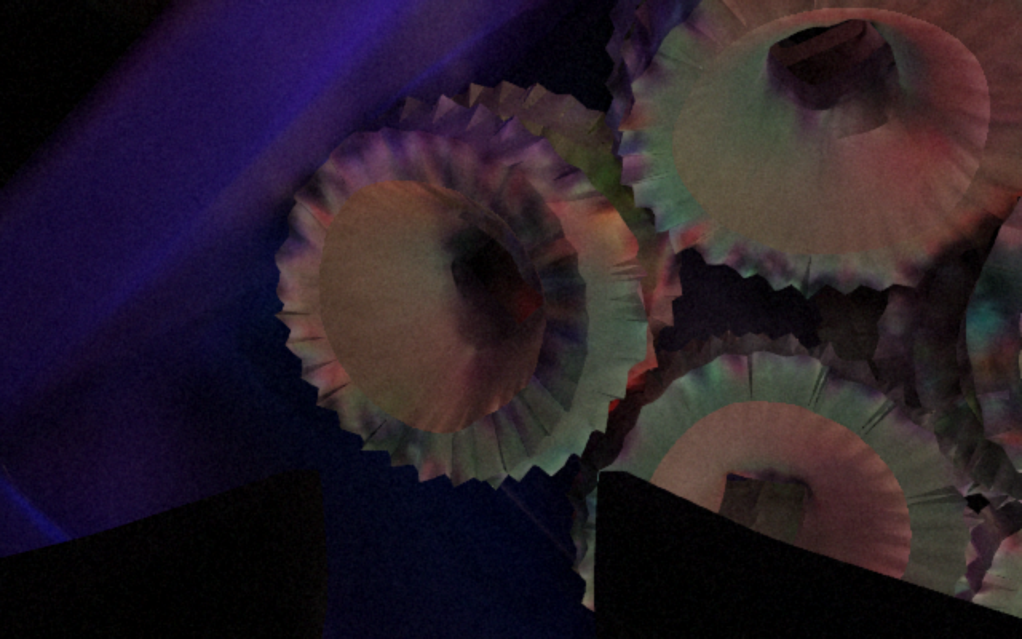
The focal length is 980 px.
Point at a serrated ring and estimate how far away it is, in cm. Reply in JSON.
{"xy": [356, 326], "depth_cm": 17.3}
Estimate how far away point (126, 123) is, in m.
0.126
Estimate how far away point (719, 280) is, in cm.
22.0
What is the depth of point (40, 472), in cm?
14.7
